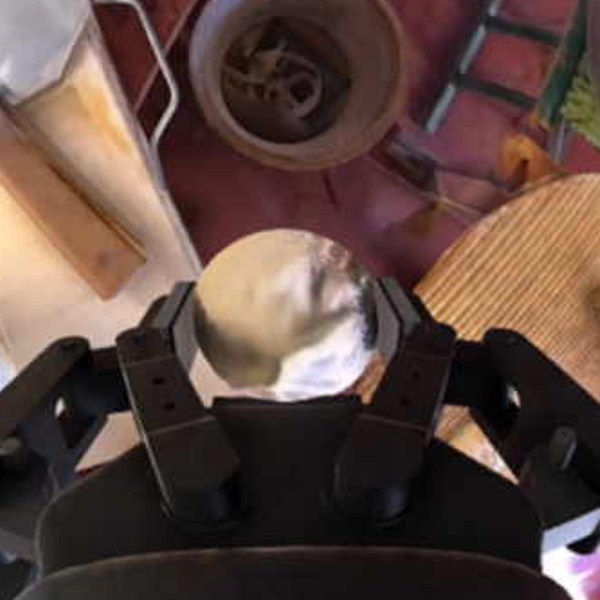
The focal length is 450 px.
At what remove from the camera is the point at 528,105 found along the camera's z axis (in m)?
0.524

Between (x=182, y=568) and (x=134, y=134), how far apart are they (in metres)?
0.206

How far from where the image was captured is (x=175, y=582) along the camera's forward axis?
28 mm

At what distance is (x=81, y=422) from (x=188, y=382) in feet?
0.149

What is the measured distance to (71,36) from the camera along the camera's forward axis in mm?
164

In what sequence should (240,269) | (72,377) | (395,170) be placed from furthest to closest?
(395,170)
(240,269)
(72,377)

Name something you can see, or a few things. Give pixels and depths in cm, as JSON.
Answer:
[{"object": "waste bin", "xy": [287, 83], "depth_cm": 52.1}]

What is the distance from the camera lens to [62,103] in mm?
180

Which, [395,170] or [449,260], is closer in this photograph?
[449,260]

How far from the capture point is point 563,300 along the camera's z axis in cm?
36.4

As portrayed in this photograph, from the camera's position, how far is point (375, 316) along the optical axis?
144mm

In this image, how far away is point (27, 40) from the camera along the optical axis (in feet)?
0.527

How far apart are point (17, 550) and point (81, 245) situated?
0.505 feet

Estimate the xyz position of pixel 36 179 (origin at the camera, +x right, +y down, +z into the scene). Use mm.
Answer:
(-120, -53, 176)

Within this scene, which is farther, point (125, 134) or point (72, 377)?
point (125, 134)

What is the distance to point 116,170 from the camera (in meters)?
0.197

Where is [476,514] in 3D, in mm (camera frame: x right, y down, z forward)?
(27, 34, 61)

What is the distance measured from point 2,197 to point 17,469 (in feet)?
0.579
